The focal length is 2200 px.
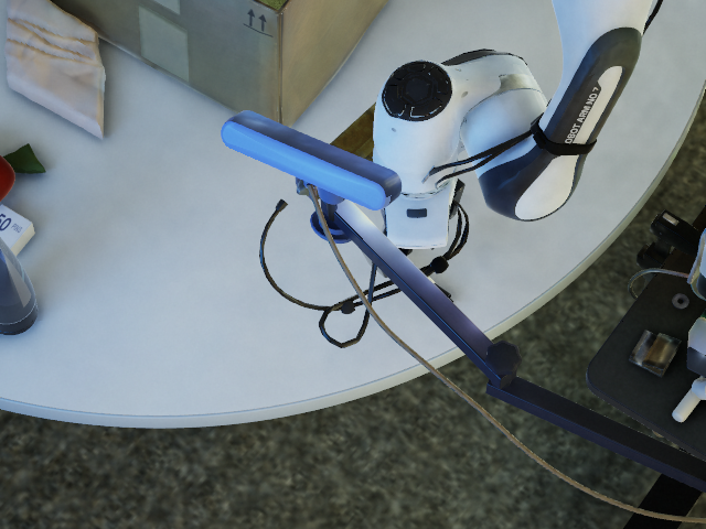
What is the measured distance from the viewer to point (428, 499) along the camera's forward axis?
3165 mm

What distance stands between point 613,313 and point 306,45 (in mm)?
964

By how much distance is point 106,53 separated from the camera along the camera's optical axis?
104.72 inches

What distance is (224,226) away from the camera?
254.9 cm

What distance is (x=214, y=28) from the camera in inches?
97.85

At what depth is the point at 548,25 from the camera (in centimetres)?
268.1

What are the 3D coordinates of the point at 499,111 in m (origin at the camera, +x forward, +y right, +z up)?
(2.199, 0.146, 0.153)

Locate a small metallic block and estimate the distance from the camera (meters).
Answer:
(660, 347), 2.440 meters

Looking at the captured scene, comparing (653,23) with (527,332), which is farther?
(527,332)

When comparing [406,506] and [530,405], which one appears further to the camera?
[406,506]

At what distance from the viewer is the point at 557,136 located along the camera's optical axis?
6.993 feet

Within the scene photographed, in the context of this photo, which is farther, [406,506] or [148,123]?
[406,506]

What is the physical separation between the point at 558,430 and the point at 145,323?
0.919m

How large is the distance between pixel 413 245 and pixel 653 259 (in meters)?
0.398

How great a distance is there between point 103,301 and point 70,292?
0.040 m

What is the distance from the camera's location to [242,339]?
97.68 inches

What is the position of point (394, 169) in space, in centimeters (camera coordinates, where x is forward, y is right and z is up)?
(224.2, 4.2, 9.7)

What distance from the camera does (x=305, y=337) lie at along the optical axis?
248.3cm

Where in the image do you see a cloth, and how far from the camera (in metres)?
[60, 60], 2.617 metres
